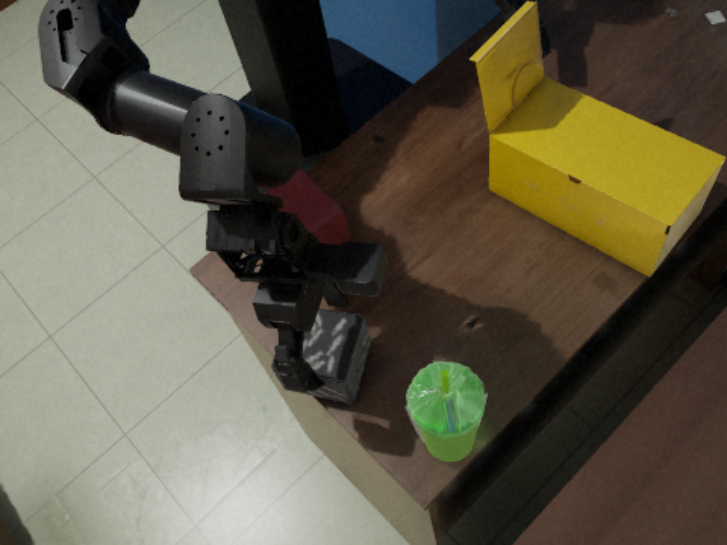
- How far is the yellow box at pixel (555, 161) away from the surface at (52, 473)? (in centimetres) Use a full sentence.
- From the yellow box at pixel (555, 161) to the surface at (52, 473) it is 149.1 centimeters.
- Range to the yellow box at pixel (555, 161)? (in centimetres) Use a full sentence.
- From the viewpoint of this photo, the yellow box at pixel (555, 161) is 94.1 centimeters away.
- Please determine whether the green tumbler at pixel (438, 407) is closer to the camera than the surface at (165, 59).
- Yes.
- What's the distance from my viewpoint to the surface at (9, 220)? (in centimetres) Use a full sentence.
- From where the picture was taken, the surface at (9, 220) is about 222.4 centimeters away.
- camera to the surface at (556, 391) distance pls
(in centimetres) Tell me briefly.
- The surface at (556, 391) sits 114.9 centimeters from the camera.
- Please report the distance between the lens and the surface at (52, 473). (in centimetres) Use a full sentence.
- Judging by eye, the surface at (52, 473) is 175.7 centimeters from the camera.
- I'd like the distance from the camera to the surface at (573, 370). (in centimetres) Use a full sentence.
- From the lens, the surface at (573, 370) is about 114.0 centimeters away.
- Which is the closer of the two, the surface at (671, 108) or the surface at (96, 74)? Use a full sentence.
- Between the surface at (671, 108) and the surface at (96, 74), the lens is nearest to the surface at (96, 74).
